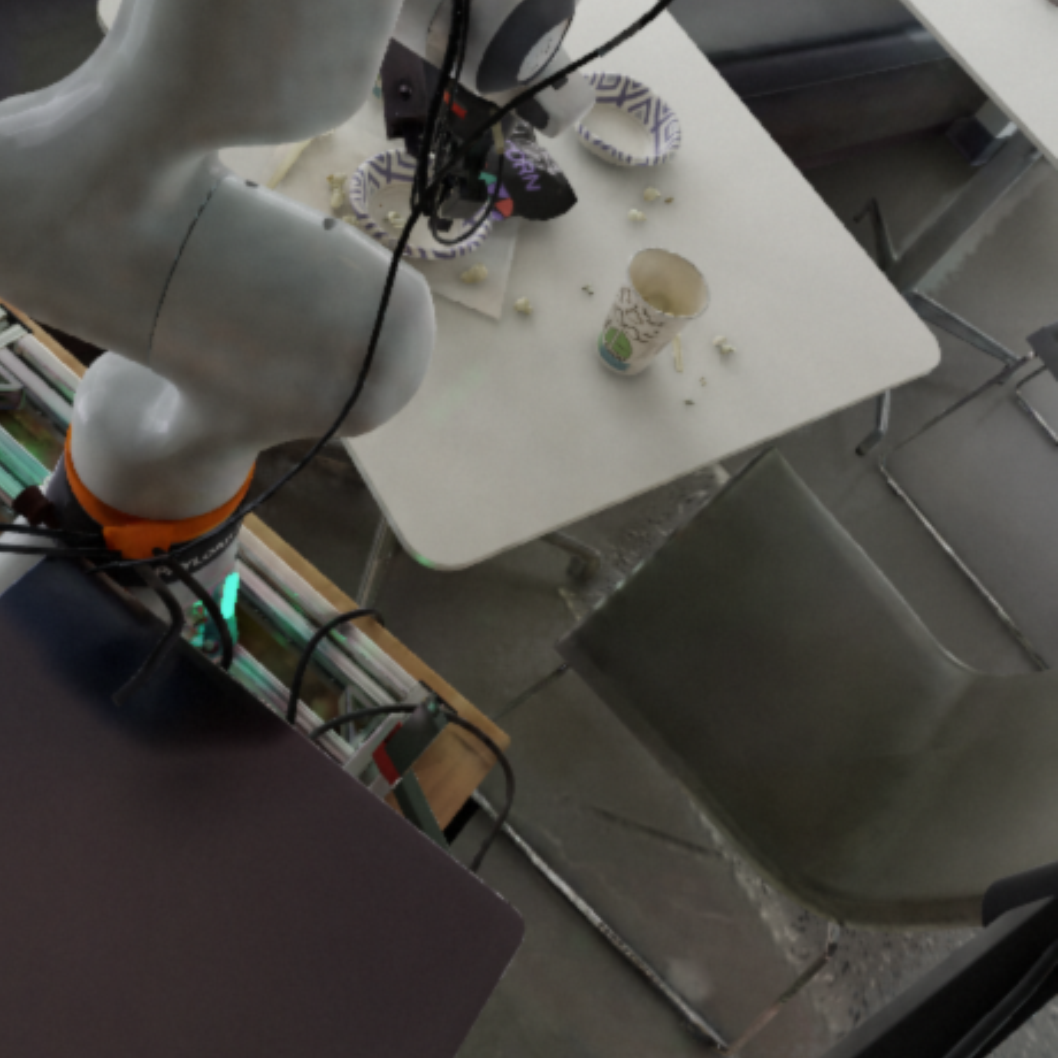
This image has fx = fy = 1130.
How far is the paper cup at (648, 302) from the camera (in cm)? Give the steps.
True size ≈ 13.0 cm
Endpoints: (598, 354), (689, 262)
Size in pixels = √((689 − 598)² + (354 − 262)²) = 129 px
Distance from the camera = focal length × true size ÷ size in pixels = 1130 × 13.0 ÷ 129 = 113.9 cm
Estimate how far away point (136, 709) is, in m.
0.647
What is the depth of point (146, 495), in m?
0.660
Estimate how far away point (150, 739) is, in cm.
64.1
